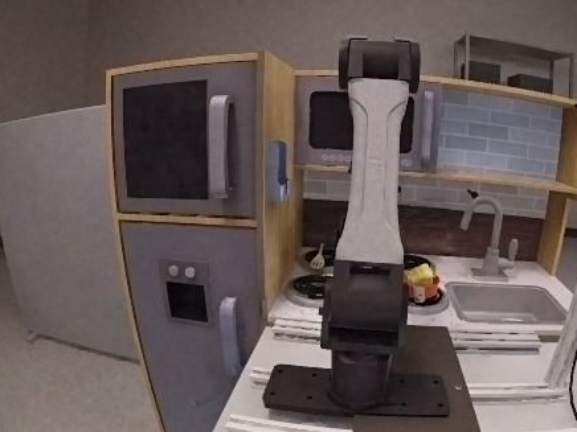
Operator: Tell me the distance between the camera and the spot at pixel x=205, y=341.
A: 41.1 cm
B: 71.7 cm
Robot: B
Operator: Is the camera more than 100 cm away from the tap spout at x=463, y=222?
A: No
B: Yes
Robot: A
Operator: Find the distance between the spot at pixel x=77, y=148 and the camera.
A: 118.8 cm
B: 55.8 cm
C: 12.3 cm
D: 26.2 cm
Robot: A
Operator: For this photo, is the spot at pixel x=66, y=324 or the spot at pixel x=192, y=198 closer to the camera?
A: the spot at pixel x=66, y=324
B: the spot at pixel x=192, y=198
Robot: B
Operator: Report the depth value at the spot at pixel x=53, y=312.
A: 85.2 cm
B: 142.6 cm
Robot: B
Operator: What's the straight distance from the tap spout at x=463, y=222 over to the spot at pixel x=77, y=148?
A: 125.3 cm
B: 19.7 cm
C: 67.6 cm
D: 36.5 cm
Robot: A
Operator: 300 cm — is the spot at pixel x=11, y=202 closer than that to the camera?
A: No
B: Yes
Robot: B
